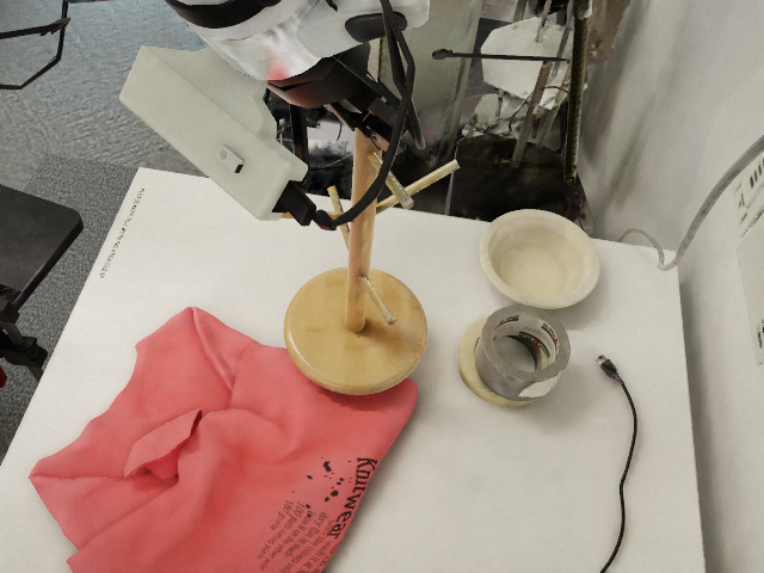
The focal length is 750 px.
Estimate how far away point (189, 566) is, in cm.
73.9
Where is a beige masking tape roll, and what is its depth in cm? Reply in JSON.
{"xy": [473, 383], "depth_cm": 87.8}
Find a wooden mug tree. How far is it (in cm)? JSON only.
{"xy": [352, 352], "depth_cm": 83.7}
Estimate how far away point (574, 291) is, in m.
0.942
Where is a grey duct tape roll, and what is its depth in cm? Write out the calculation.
Pixel: (516, 389)
Edges: (499, 396), (542, 310)
Apparent size = √((542 − 499)² + (396 − 310)²) = 96 px
Actual size ≈ 11.2 cm
Distance from the camera = focal length × actual size / apparent size = 750 × 11.2 / 96 = 87.5 cm
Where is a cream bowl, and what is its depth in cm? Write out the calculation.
Pixel: (556, 277)
Edges: (478, 246), (600, 271)
Apparent size = √((600 − 478)² + (271 − 246)²) = 125 px
Actual size ≈ 15.8 cm
Distance from the camera = focal length × actual size / apparent size = 750 × 15.8 / 125 = 94.8 cm
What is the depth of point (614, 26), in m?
1.524
